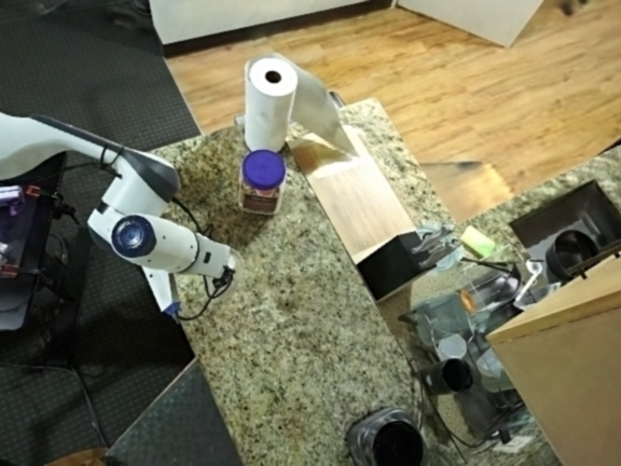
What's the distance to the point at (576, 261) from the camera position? Its depth is about 6.0 ft.
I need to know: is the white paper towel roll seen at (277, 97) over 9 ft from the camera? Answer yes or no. No.
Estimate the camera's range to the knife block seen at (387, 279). 4.3 ft.
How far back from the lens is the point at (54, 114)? I'd say 8.0 ft.
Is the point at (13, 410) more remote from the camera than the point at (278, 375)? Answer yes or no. Yes.
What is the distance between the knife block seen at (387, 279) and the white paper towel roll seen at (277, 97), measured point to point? Looks like 1.9 ft.
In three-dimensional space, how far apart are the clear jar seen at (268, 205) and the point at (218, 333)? Roughly 1.2 ft in a straight line.
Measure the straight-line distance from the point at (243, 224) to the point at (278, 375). Close to 1.4 ft.
